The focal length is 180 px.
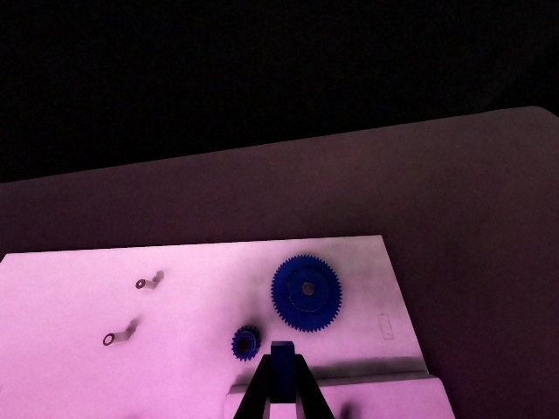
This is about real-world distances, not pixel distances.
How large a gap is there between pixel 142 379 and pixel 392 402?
0.590ft

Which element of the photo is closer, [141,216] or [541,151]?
[141,216]

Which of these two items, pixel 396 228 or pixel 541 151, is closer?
pixel 396 228

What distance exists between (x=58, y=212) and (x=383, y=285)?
36.4 centimetres

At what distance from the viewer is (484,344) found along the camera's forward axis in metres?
0.153

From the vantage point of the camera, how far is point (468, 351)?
0.496ft

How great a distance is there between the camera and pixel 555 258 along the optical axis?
0.620 feet

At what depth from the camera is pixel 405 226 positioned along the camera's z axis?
0.205m

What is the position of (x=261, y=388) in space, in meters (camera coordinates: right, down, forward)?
(-0.007, 0.074, 0.075)

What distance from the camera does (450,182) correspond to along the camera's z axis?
0.773 ft

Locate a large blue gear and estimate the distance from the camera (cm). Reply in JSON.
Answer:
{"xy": [325, 283], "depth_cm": 15.1}

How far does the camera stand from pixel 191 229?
0.202m

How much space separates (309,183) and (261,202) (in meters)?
0.067

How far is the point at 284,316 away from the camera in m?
0.148

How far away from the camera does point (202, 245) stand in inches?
7.35

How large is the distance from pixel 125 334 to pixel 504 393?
0.980 ft

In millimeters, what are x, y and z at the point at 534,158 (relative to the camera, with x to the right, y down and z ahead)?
(363, -73, 258)

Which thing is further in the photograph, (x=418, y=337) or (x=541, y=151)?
(x=541, y=151)
